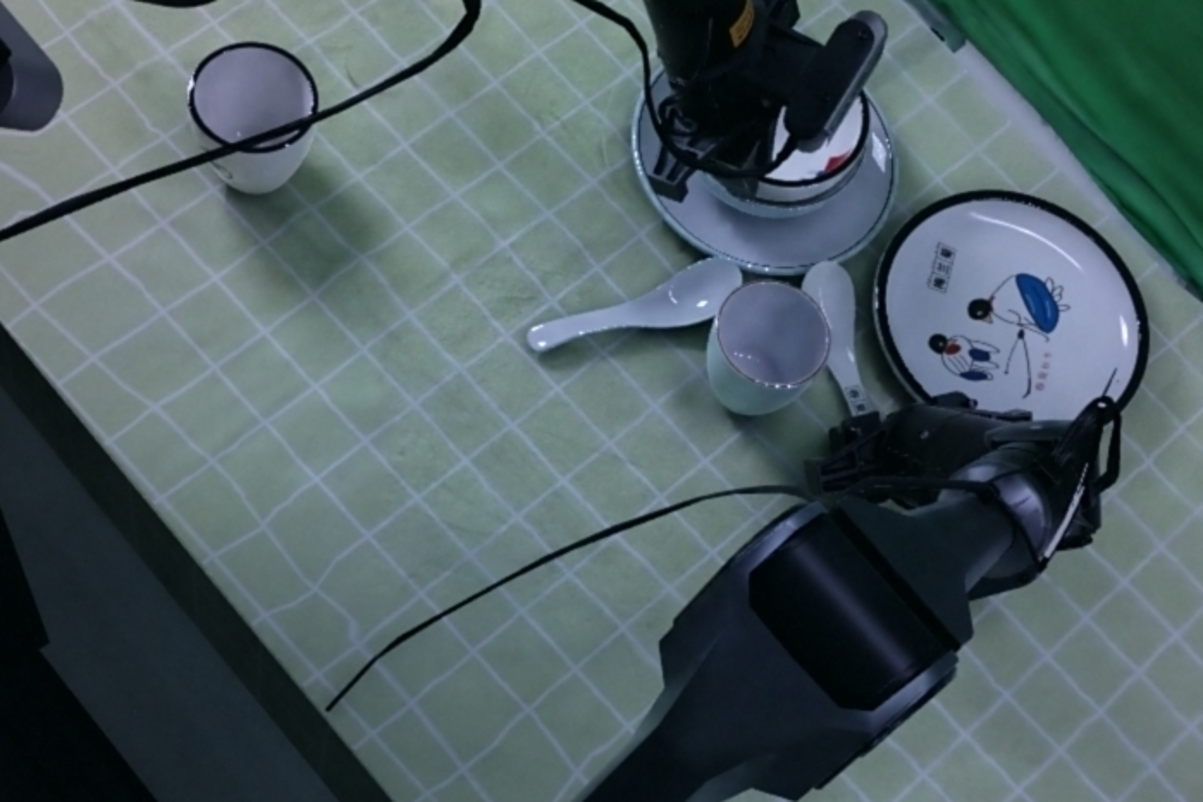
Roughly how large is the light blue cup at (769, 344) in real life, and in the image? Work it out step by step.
Actual size ≈ 8.1 cm
Endpoints: (769, 278), (769, 412)
Apparent size = 412 - 278 = 134 px
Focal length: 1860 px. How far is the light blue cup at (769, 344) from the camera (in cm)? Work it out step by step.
Depth = focal length * actual size / apparent size = 1860 * 8.1 / 134 = 112.4 cm
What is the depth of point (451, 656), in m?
1.10
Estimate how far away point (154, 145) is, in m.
1.17
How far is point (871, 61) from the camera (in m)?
1.04
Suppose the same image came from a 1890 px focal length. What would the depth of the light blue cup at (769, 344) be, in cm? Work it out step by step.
Depth = focal length * actual size / apparent size = 1890 * 8.1 / 134 = 114.2 cm
